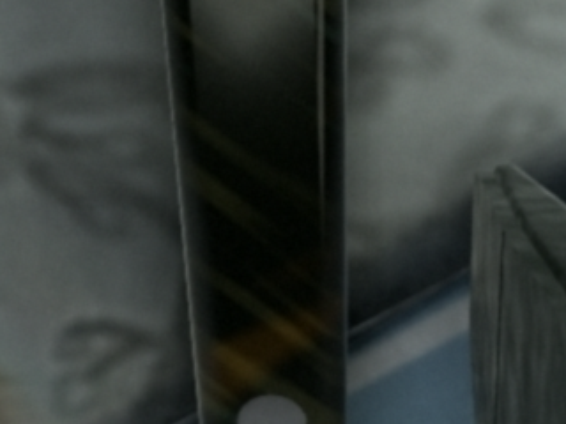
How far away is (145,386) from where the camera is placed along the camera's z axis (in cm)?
12.1

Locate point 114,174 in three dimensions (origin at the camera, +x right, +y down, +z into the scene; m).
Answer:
(-0.014, -0.003, 0.110)

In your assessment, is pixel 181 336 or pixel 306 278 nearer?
pixel 306 278

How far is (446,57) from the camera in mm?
103

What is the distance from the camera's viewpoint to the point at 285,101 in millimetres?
90

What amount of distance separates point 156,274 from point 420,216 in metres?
0.023

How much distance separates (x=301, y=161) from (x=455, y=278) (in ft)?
0.081

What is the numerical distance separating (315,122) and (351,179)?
19 mm

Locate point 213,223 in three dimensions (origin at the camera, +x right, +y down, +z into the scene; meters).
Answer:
(-0.005, 0.001, 0.095)

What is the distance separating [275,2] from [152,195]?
0.029 meters

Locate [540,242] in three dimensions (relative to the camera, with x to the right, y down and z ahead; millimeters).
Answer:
(13, 2, 69)

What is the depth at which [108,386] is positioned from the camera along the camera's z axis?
4.76 inches

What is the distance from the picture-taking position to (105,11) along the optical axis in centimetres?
10.2

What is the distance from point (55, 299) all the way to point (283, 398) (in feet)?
0.082

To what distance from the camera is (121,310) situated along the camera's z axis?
11.6 centimetres

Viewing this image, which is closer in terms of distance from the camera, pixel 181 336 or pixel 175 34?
pixel 175 34

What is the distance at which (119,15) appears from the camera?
0.336 feet

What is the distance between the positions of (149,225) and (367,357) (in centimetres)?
2.1

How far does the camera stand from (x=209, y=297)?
98mm

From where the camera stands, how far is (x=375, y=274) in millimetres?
113
